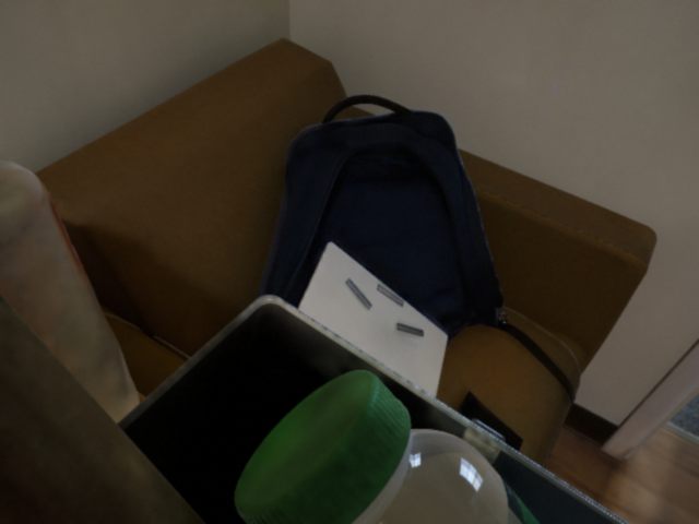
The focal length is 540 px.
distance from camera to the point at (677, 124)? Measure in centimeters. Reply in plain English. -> The point at (677, 124) is at a depth of 83.3 centimeters.
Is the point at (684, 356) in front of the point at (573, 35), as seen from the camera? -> No
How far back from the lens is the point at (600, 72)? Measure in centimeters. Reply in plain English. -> From the lens, the point at (600, 72) is about 84.9 centimeters away.
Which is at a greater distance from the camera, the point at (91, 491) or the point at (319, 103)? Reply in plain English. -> Looking at the point at (91, 491) and the point at (319, 103), the one further back is the point at (319, 103).
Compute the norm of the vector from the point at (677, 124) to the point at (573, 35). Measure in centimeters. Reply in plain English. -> In the real scene, the point at (677, 124) and the point at (573, 35) are separated by 21.2 centimeters, point to point.
